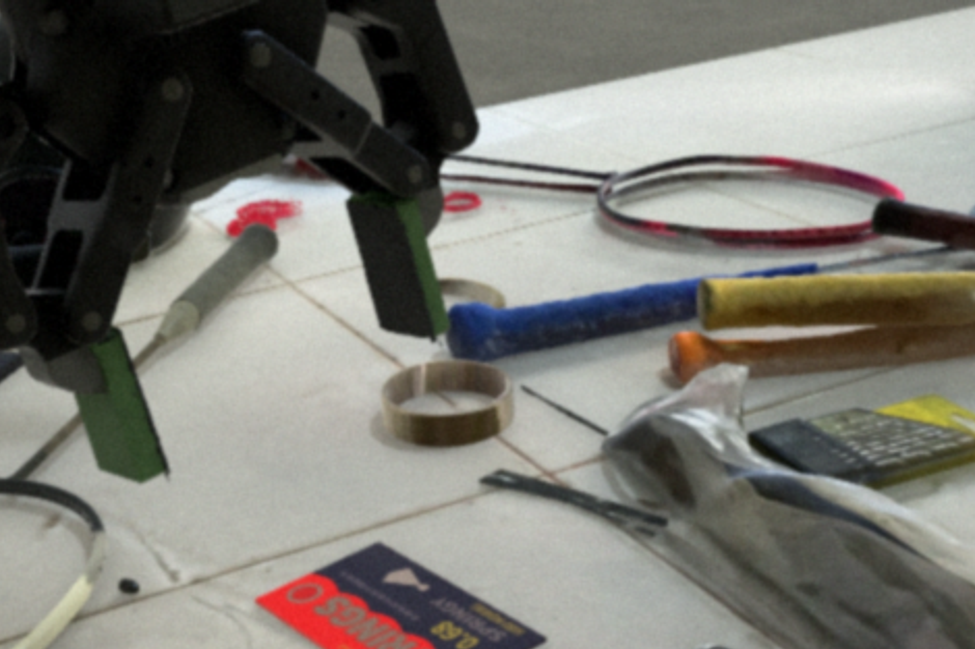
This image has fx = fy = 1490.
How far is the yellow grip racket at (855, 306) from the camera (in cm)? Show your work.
Actual size: about 3.2 cm
Edges: (855, 273), (856, 325)
Apparent size = sqrt((856 - 855)^2 + (325 - 273)^2) = 52 px
Distance from the camera = focal length * actual size / apparent size = 1490 * 3.2 / 52 = 91.7 cm
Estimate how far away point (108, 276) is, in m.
0.35
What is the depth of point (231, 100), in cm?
36.5
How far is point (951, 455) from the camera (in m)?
0.82
